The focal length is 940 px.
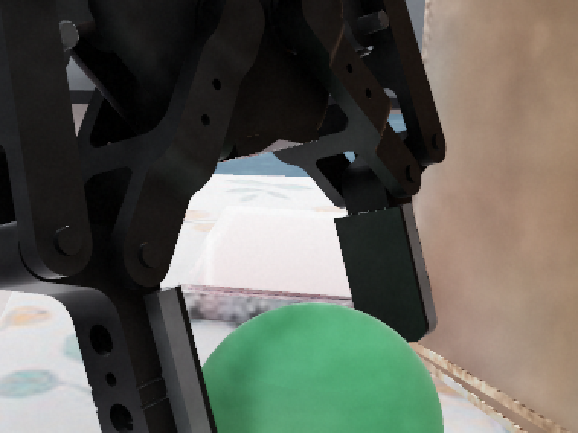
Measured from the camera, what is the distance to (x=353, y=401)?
201 millimetres

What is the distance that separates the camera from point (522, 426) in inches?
11.43

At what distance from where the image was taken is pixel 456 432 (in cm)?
29.3

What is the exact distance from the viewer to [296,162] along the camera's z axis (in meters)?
0.26

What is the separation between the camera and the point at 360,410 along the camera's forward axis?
0.20m

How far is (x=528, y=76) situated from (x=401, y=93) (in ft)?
0.14

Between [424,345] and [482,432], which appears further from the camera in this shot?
[424,345]

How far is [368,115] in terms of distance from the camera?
235 millimetres

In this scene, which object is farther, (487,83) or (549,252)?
(487,83)

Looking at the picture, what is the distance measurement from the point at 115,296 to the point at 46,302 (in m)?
0.22

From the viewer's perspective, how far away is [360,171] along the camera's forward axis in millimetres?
260

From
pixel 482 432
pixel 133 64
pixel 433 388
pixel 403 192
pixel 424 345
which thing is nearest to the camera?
pixel 133 64

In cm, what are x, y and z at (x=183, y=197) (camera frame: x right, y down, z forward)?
(-2.1, -0.4, 18.7)

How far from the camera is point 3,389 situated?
0.31 metres

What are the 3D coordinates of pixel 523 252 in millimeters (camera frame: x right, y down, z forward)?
(72, 11, 285)

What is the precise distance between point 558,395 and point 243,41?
14.7cm

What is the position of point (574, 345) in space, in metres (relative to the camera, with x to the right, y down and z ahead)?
(0.081, 0.037, 0.266)

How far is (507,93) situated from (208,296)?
0.15 meters

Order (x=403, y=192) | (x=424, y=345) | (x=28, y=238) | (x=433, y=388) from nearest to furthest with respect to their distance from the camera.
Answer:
(x=28, y=238) → (x=433, y=388) → (x=403, y=192) → (x=424, y=345)

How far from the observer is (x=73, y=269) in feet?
0.54

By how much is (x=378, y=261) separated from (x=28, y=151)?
122 millimetres
